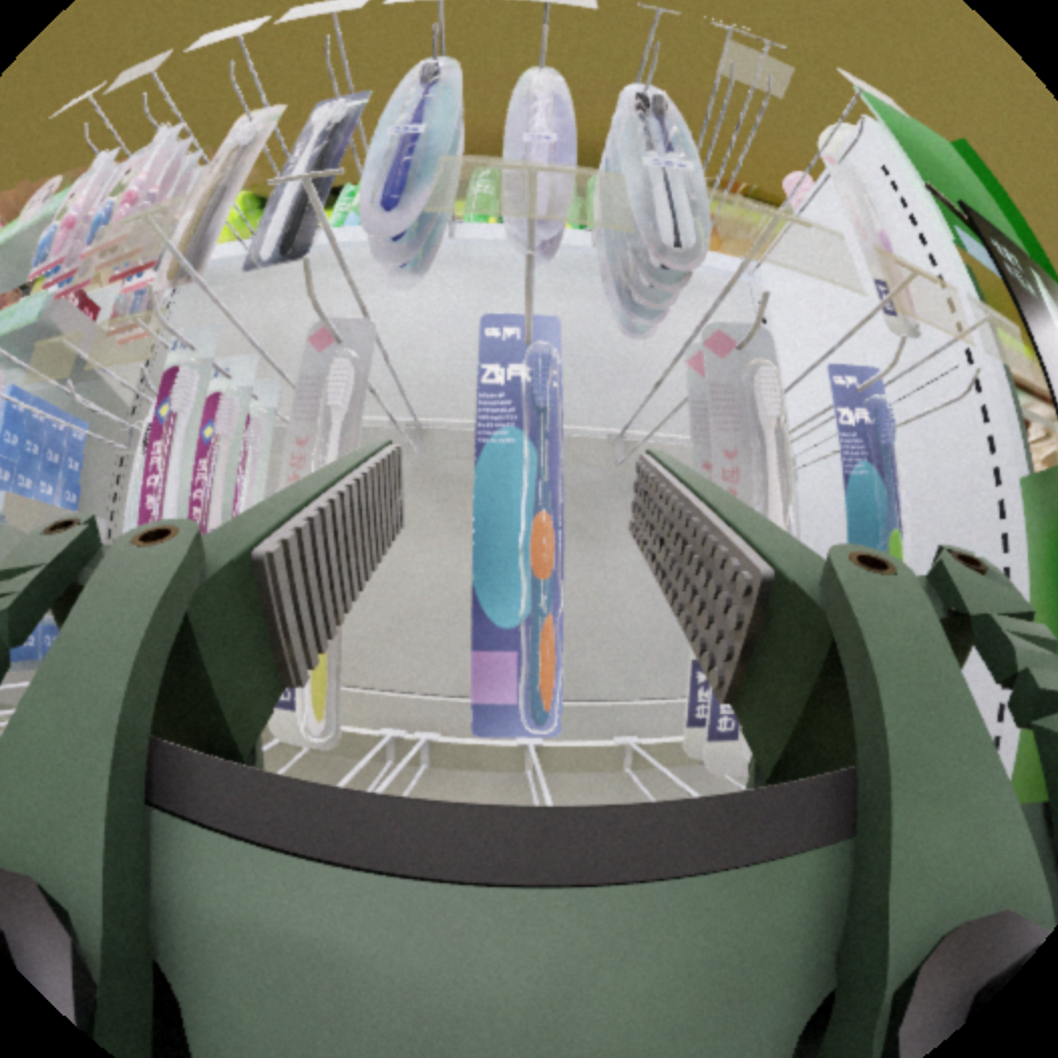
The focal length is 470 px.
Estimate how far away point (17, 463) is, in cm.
34.0
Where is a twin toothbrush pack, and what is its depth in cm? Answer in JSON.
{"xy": [672, 149], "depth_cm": 26.1}
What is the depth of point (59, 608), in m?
0.04
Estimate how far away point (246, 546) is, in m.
0.05
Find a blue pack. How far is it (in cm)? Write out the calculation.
Location: (515, 393)
Edge pixels: (470, 525), (565, 525)
Size in the image = 565 - 470 = 95 px
True size: about 4.5 cm
Distance = focal length * true size / size in the image = 470 * 4.5 / 95 = 22.3 cm
